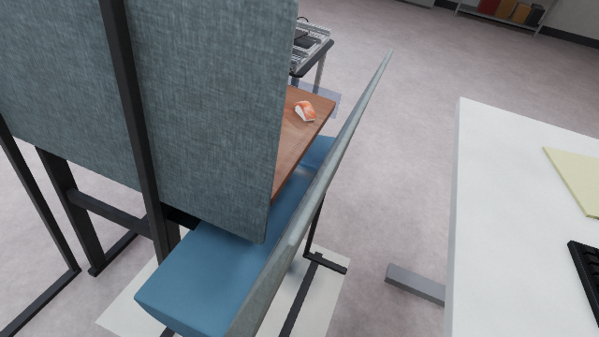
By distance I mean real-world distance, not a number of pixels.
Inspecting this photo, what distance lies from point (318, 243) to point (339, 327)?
33.7 centimetres

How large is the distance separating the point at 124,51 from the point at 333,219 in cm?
116.0

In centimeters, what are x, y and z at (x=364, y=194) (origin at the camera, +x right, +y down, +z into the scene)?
(31.9, 12.6, 163.5)

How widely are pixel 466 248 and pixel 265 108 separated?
37.0 centimetres

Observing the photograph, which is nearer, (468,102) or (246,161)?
(246,161)

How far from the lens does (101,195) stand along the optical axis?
138.5 centimetres

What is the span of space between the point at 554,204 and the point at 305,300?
2.703ft

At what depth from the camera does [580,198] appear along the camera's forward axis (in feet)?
2.095

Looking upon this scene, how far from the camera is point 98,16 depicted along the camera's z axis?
465 millimetres

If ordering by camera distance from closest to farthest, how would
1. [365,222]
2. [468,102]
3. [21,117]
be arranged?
[21,117]
[468,102]
[365,222]

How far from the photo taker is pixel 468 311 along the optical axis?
17.02 inches

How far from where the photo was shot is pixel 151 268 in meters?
1.182

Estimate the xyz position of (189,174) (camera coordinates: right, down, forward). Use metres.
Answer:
(-0.198, 0.011, 0.600)

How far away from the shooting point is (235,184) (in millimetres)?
569

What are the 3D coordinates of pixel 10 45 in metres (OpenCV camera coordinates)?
(-0.498, -0.212, 0.575)

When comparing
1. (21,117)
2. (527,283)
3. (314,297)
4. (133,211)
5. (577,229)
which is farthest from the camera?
(133,211)

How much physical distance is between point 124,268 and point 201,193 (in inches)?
29.89

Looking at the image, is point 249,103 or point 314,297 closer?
point 249,103

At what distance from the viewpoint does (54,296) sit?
3.470 ft

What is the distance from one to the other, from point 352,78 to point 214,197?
7.168 ft

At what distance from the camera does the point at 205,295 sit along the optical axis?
0.641m

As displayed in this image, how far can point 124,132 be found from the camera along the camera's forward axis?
1.965ft

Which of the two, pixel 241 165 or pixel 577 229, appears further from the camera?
pixel 577 229
